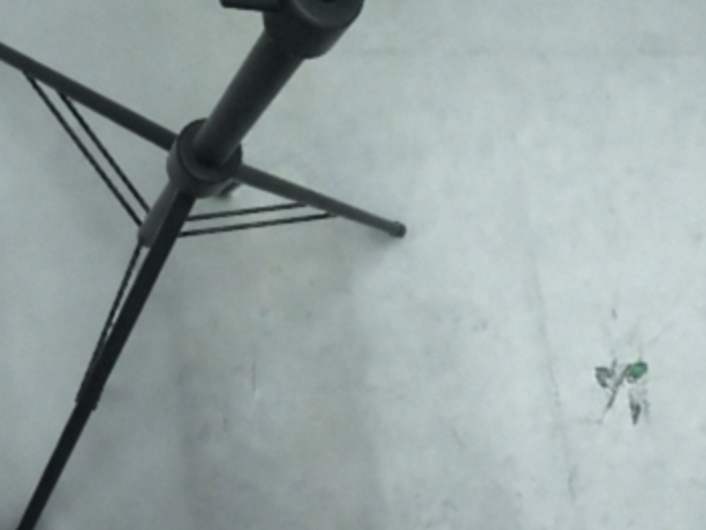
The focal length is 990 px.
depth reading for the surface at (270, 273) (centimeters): 95
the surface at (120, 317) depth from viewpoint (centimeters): 68
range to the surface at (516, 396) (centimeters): 102
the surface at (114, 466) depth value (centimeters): 87
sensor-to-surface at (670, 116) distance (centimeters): 115
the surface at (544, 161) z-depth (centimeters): 108
